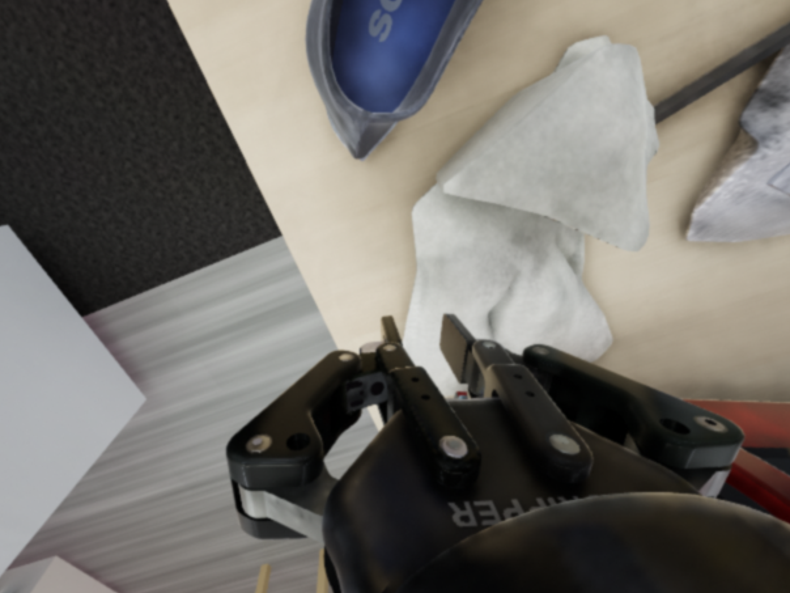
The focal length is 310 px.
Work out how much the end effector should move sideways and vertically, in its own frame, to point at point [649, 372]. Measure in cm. Right: 24.5cm / down: 8.6cm
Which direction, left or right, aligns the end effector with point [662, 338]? Right
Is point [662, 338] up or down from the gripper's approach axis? Down
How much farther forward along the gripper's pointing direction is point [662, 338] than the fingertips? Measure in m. 0.080m
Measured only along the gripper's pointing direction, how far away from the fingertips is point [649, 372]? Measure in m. 0.085m
